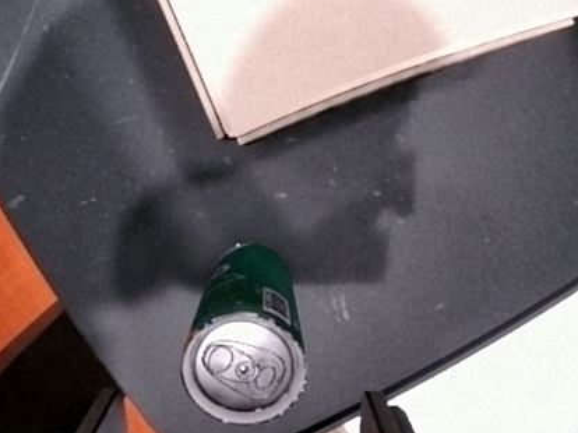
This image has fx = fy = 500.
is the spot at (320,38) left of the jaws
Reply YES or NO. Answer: NO
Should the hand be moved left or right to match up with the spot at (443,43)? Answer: Right
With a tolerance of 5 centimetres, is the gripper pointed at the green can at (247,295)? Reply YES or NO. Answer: YES
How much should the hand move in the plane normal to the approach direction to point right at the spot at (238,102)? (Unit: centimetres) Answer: Left 0.3 centimetres, then up 10.9 centimetres
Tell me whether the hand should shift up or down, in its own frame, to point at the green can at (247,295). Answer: Up
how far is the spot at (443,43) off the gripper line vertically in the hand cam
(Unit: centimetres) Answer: Up 14.0 centimetres
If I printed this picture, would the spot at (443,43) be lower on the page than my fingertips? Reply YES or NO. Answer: NO
